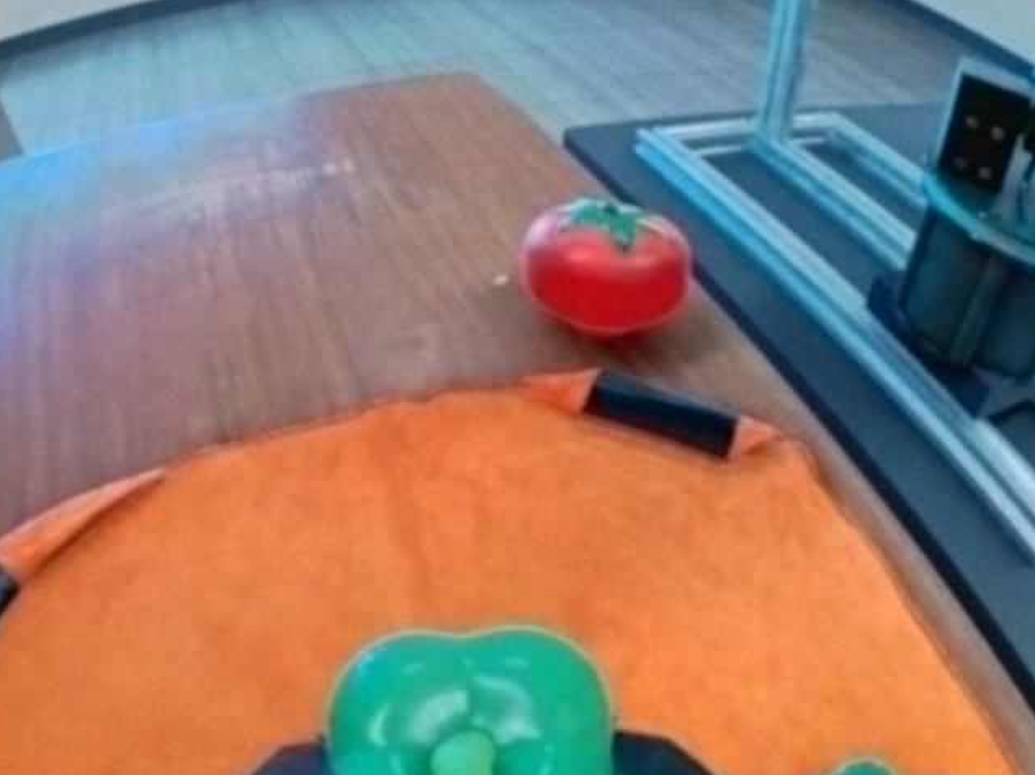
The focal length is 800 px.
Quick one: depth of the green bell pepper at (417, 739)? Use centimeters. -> 10.4 centimeters
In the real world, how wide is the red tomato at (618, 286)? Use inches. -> 2.2 inches
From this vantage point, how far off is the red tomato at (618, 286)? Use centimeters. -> 24.6 centimeters
